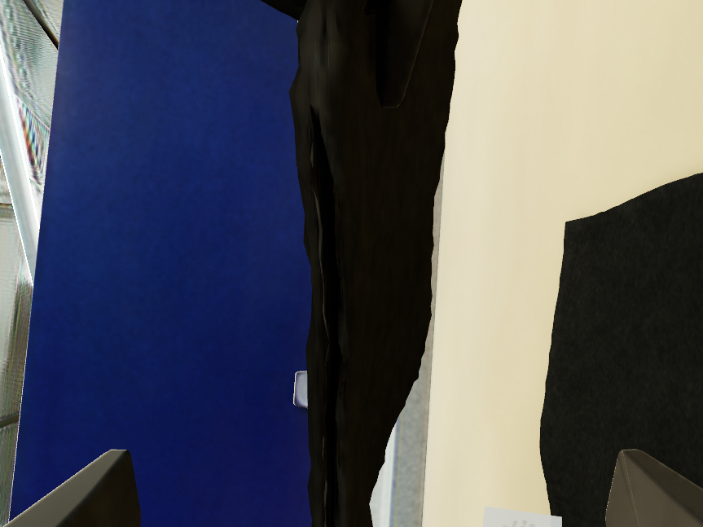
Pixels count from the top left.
What is the distance between the camera and point (x=179, y=221), in mm? Leave out the unit.
780

Could you check which is nearer to the camera, point (x=414, y=498) or point (x=485, y=503)?
point (x=485, y=503)

Please identify which of point (x=597, y=348) and point (x=69, y=434) is nearest the camera.
point (x=597, y=348)

